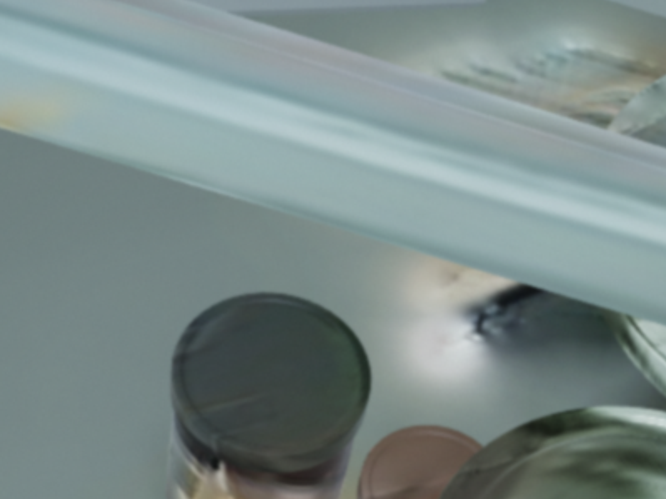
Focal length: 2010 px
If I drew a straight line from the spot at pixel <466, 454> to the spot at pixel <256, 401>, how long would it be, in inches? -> 3.7 inches.
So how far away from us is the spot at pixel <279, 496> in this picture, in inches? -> 27.6 inches.
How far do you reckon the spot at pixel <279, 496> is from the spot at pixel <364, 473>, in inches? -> 1.6 inches.
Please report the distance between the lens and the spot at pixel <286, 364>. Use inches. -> 27.7 inches.
